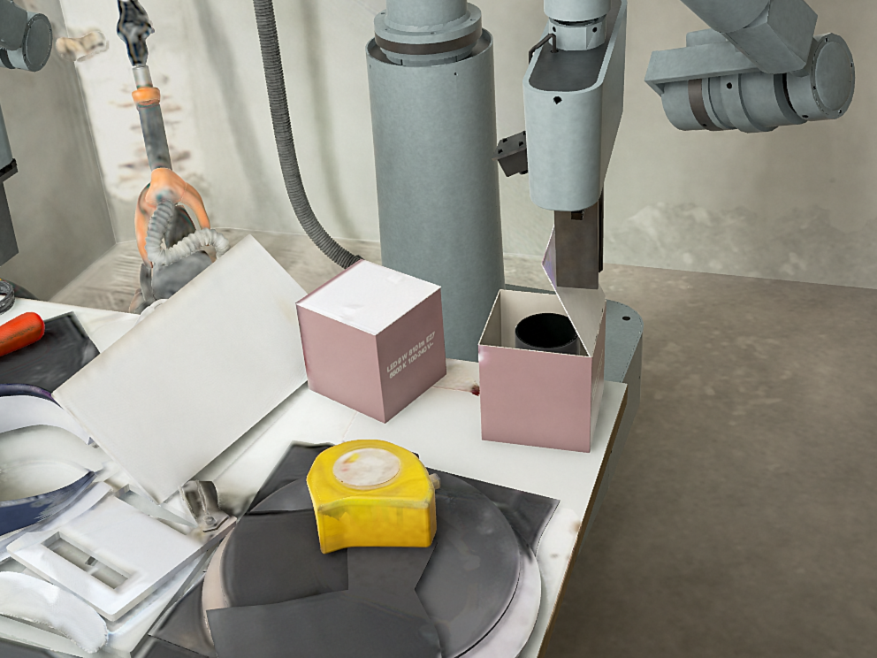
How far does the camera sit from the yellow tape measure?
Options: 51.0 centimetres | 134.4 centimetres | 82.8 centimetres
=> 82.8 centimetres
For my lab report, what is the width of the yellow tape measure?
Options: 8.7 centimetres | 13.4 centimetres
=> 8.7 centimetres
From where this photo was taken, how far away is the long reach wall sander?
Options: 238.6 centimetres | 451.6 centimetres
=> 238.6 centimetres
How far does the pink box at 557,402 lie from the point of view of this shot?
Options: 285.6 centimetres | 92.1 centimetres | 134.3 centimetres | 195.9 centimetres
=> 92.1 centimetres
